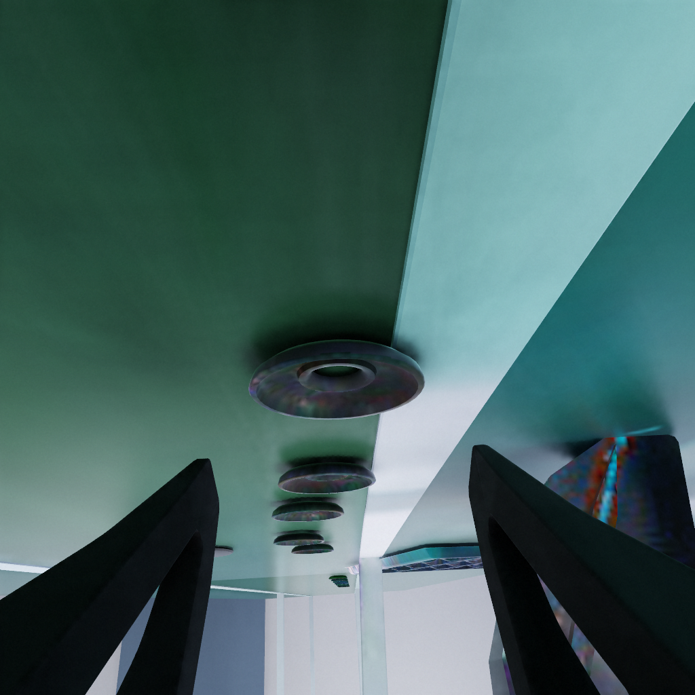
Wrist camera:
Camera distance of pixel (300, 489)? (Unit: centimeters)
The camera is separated from pixel (300, 489) by 23.1 cm.
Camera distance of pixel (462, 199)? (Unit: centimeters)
The camera is separated from pixel (462, 199) by 7.3 cm.
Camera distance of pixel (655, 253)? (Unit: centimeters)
The camera is separated from pixel (655, 253) by 9.0 cm.
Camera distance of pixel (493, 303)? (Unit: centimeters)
The camera is separated from pixel (493, 303) by 10.0 cm.
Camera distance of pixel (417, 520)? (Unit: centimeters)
The camera is separated from pixel (417, 520) by 38.7 cm.
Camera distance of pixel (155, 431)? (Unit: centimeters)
The camera is separated from pixel (155, 431) by 16.6 cm.
